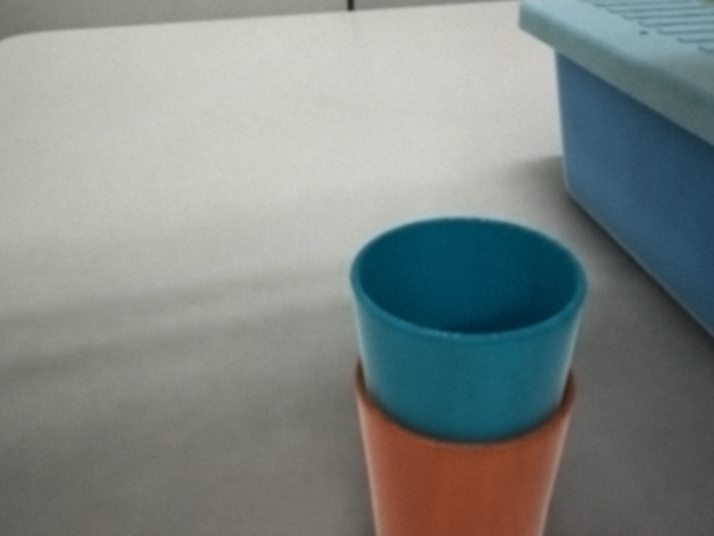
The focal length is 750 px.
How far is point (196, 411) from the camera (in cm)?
21.6
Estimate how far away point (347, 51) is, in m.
0.60
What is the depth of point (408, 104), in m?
0.48
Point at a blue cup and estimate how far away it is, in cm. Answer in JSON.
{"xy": [507, 307], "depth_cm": 15.3}
